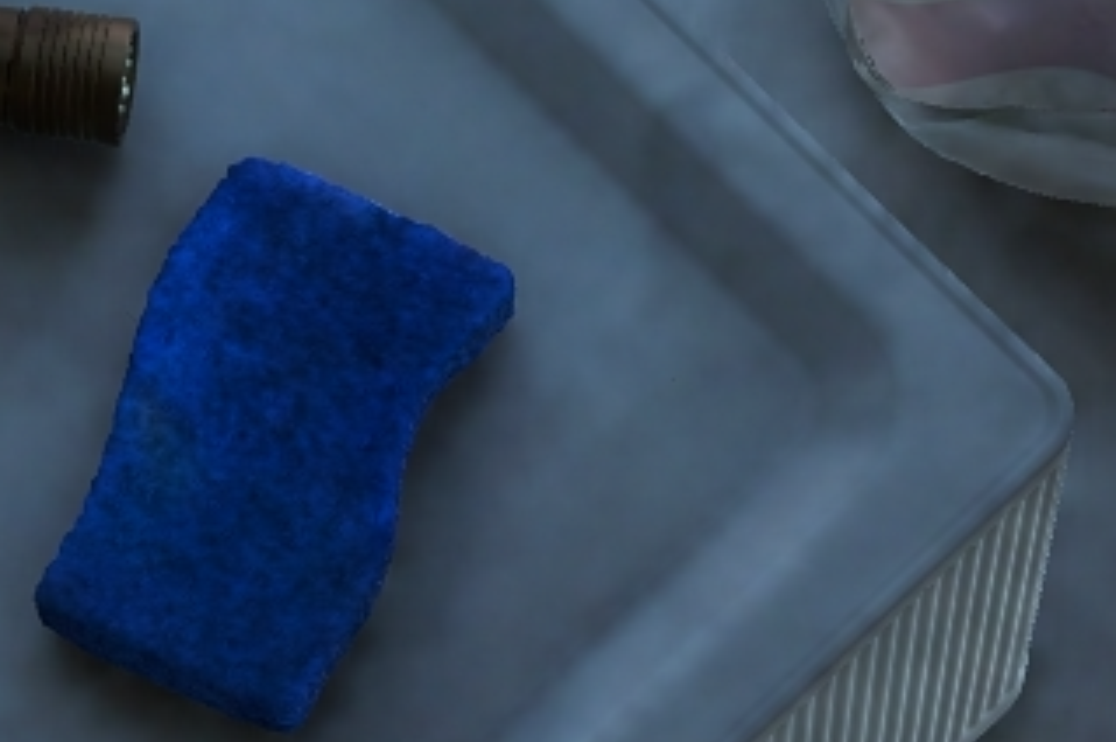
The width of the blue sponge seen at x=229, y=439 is 6.3 cm.
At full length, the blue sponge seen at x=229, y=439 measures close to 11.3 cm.
